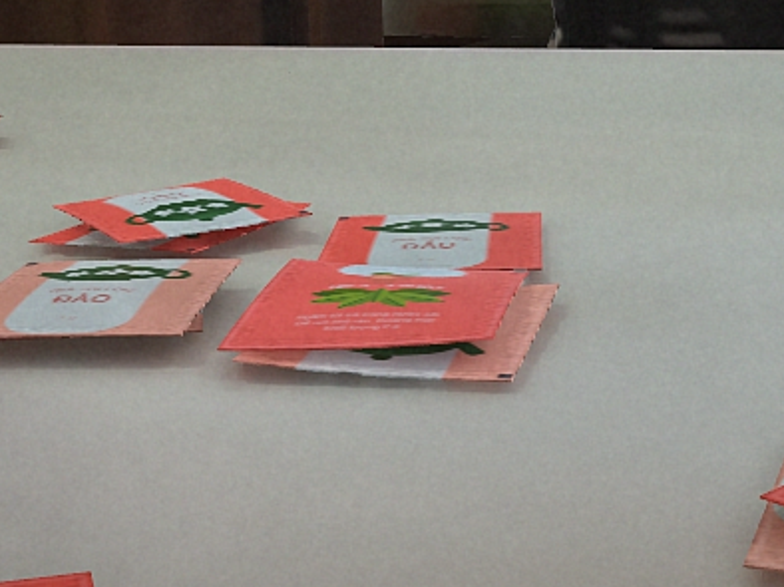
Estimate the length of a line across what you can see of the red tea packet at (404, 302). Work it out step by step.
Physical span ≈ 6.5 cm
Endpoints: (248, 305), (510, 300)
Apparent span = √((510 − 248)² + (305 − 300)²) = 262 px
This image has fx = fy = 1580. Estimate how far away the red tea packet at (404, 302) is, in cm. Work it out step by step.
Distance from the camera = focal length × physical span ÷ apparent span = 1580 × 6.5 ÷ 262 = 39.2 cm
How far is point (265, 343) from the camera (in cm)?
37.5
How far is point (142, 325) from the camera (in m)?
0.393
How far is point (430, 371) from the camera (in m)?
0.358
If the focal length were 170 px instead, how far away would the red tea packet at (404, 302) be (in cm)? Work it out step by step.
Distance from the camera = focal length × physical span ÷ apparent span = 170 × 6.5 ÷ 262 = 4.2 cm
